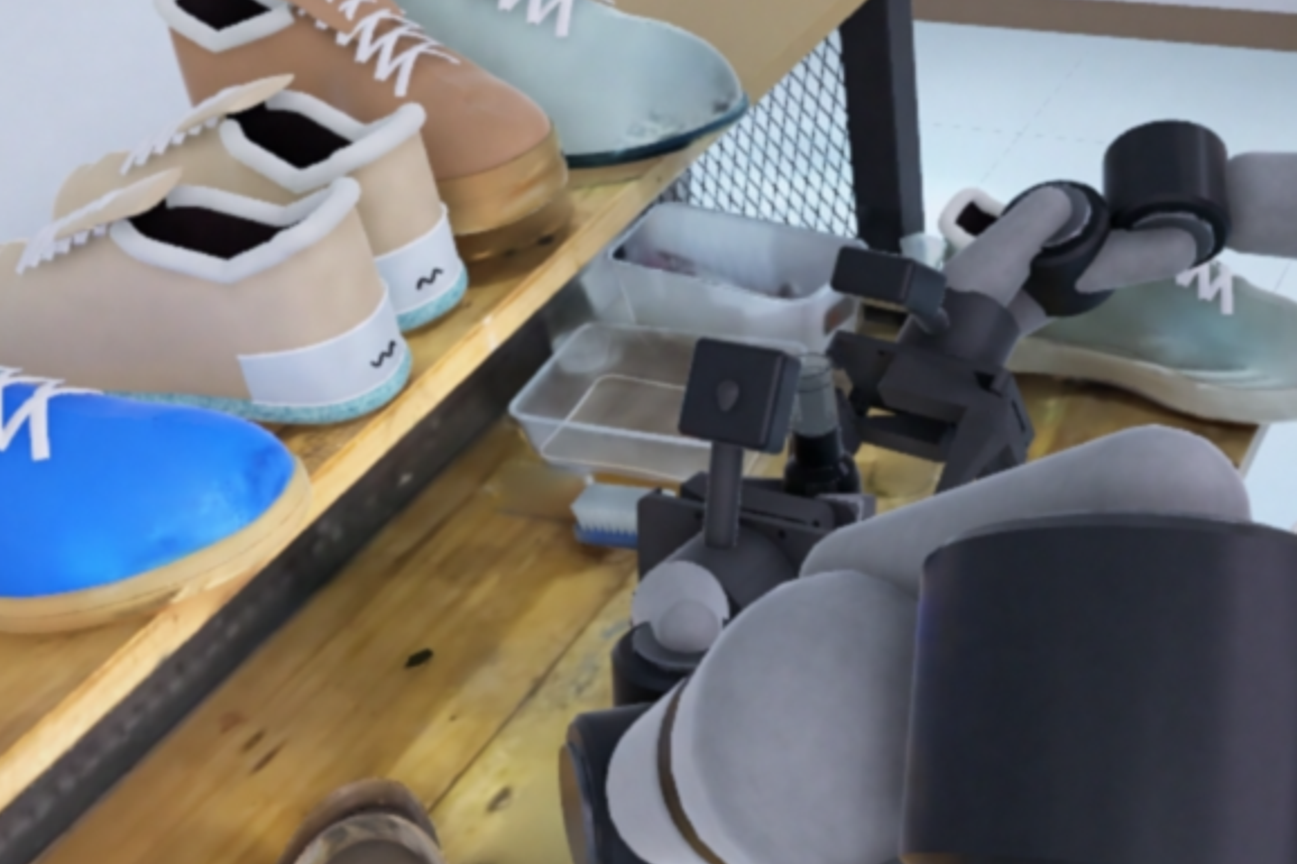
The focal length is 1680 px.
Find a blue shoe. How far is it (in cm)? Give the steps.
Position in the image: (19, 474)
Opposite edges: (11, 632), (53, 379)
Size in the image = √((53 − 11)² + (632 − 379)²) = 256 px
Physical size ≈ 9.7 cm
Distance from the camera = focal length × physical size ÷ size in the image = 1680 × 9.7 ÷ 256 = 63.7 cm
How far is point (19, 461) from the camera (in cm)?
61.9
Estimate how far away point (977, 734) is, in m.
0.29
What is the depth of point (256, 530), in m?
0.63
